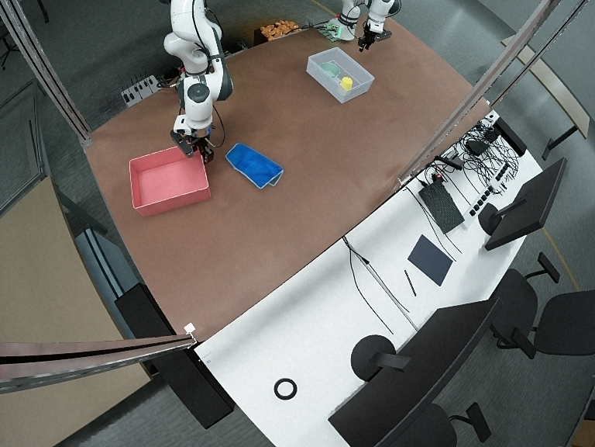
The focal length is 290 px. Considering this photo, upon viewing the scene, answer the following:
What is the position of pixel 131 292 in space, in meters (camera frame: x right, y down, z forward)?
(-0.718, 0.296, 1.110)

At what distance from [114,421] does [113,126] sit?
1835 millimetres

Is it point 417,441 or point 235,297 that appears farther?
point 417,441

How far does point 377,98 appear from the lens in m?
1.540

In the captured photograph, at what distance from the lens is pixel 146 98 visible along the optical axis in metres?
1.334

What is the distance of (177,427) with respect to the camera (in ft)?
4.765

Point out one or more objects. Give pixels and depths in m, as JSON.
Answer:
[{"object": "translucent box", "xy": [313, 63], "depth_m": 1.436}, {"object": "blue cloth", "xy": [273, 172], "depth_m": 1.270}, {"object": "pink box", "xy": [154, 195], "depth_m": 1.164}]

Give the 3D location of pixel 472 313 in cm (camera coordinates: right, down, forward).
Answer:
(54.8, 28.1, 78.3)

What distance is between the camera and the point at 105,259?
1.302m

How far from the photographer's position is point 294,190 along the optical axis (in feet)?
4.150

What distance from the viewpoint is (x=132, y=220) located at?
111.6 cm

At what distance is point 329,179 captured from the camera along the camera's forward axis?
4.293 ft

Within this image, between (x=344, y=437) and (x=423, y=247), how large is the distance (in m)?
0.881

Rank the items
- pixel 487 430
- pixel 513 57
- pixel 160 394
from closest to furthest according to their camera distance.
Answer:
pixel 513 57, pixel 487 430, pixel 160 394

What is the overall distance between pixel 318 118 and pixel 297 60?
0.461 metres

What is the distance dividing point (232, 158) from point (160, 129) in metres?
0.414

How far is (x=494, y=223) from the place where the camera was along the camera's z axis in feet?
4.502

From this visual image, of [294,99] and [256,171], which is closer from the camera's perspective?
[256,171]
